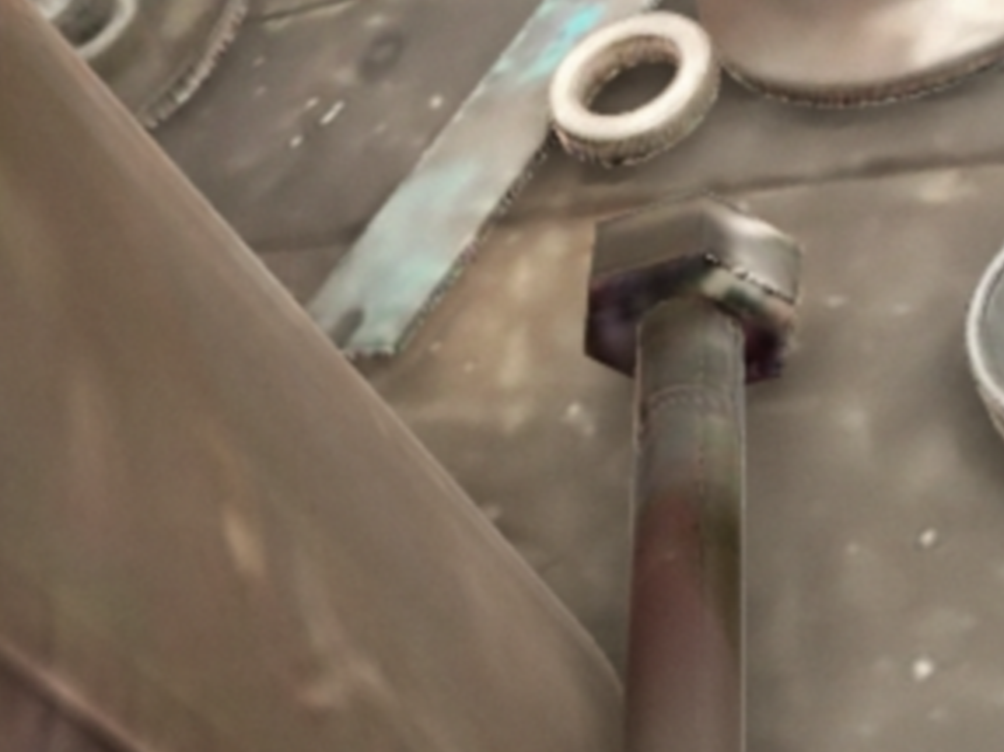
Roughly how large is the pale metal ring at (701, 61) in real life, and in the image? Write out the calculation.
True span ≈ 2.8 cm
Edge pixels: (553, 129), (713, 48)
Span in the image = sqrt((713 - 553)^2 + (129 - 48)^2) = 179 px
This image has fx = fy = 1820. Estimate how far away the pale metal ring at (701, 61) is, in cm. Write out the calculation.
Distance from the camera = focal length * true span / span in the image = 1820 * 2.8 / 179 = 28.5 cm
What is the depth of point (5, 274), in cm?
13.8
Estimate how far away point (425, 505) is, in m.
0.190
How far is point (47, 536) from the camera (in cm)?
14.2
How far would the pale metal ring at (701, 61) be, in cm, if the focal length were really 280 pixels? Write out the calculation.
Distance from the camera = focal length * true span / span in the image = 280 * 2.8 / 179 = 4.4 cm
